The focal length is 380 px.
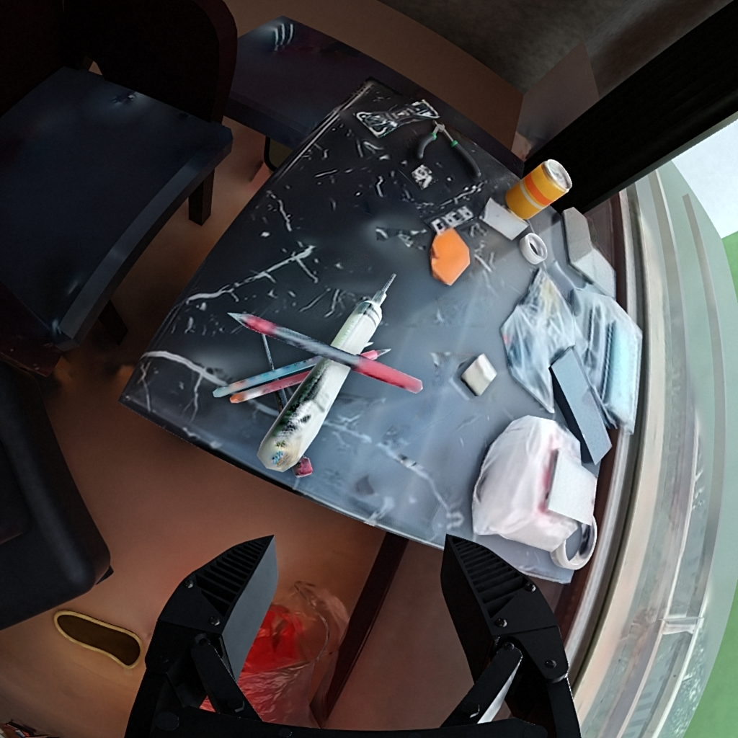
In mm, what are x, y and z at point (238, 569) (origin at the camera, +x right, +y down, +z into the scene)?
(-47, 73, 119)

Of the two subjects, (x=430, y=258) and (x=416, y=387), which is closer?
(x=416, y=387)

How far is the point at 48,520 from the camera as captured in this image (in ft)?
1.49

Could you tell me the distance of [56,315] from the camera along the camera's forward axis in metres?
0.41

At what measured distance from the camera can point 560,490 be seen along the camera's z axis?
1.164ft

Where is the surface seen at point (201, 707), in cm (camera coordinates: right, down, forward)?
(-32.7, 66.0, 47.9)

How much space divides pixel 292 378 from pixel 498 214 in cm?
37.9

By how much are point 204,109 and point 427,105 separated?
40.6cm

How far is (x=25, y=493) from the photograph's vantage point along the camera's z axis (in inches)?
17.29

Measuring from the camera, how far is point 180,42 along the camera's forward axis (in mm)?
408

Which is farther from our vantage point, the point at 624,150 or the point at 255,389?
the point at 624,150

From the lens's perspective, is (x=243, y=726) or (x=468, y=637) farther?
(x=468, y=637)

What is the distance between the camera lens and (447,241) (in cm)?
43.0

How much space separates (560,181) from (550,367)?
10.31 inches

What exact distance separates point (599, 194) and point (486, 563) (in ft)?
3.13

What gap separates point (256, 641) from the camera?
2.143 ft

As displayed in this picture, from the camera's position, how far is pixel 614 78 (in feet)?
3.01
